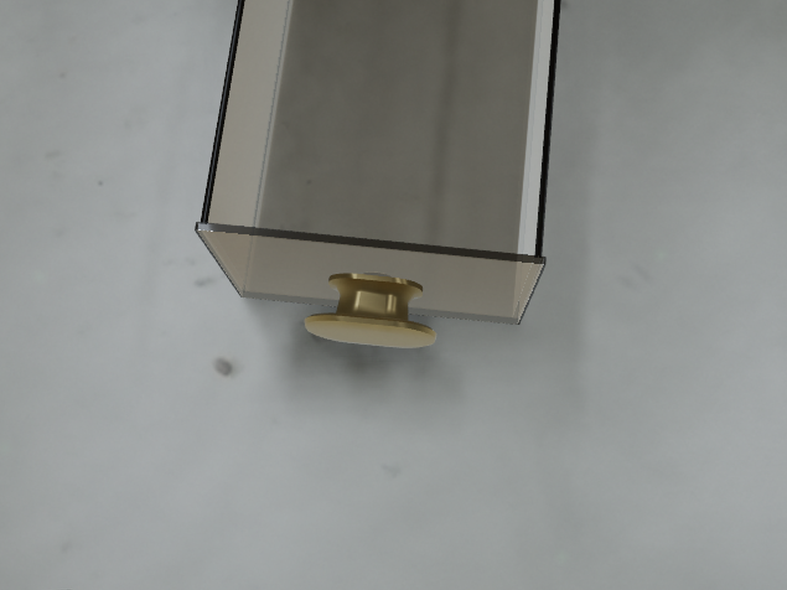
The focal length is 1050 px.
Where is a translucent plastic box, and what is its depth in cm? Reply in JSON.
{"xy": [376, 133], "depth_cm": 29.7}
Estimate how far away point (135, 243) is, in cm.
28.7
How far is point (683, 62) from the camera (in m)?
0.310
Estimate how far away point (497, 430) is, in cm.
27.8
